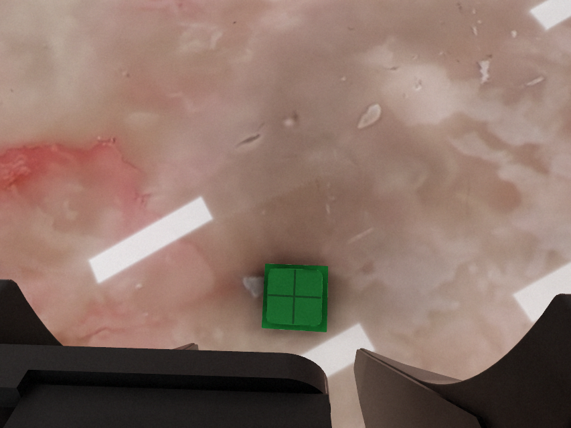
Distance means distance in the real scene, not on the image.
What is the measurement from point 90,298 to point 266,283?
0.352 feet

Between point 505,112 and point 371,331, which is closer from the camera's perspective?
point 371,331

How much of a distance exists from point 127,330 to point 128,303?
0.049ft

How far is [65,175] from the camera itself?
25.1cm

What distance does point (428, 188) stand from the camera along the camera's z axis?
8.95 inches

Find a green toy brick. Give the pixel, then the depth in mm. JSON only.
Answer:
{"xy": [298, 306], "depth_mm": 196}

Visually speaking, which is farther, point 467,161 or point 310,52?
point 310,52

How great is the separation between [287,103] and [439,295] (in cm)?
13.8

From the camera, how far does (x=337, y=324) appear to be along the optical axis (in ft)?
0.706

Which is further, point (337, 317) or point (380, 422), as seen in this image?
point (337, 317)

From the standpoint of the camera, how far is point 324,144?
0.239 metres

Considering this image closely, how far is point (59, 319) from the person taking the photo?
0.755 feet

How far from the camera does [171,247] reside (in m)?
0.234

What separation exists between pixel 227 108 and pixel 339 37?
0.082 metres

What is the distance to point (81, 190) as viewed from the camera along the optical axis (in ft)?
0.814

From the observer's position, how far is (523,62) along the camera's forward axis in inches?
9.41

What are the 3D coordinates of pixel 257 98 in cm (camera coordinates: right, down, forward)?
(-1.8, -7.1, 25.1)

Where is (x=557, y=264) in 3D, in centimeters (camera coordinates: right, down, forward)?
(13.6, 2.5, 21.2)
